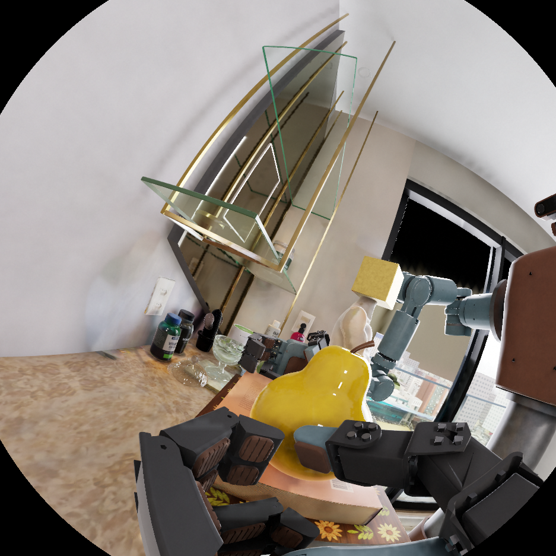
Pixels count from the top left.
Distance of the glass lid near (186, 372) from the lens? Use cm. No need to be exact. 53 centimetres, roughly.
Quick sanity check: the glass bowl near (222, 350) more than 28 centimetres out from the camera? Reply YES or NO. YES
what depth is the green jar near (164, 334) at
Use cm. No need to be exact. Depth: 57 centimetres.
Range to the surface at (288, 380)? Use cm. No need to be exact. That's 15 centimetres.
What's the range from the camera to the surface at (202, 290)? Use cm. No need to be exact. 74 centimetres or so.
Depth to the surface at (377, 455), please. Use cm. No need to be exact. Close to 6 centimetres.
Let me know the depth of the surface at (311, 375). Use cm. No need to be exact. 15 centimetres.
What distance is there between the green jar near (164, 334) and the glass bowl near (222, 350)? Use cm. No need to be exact. About 17 centimetres.
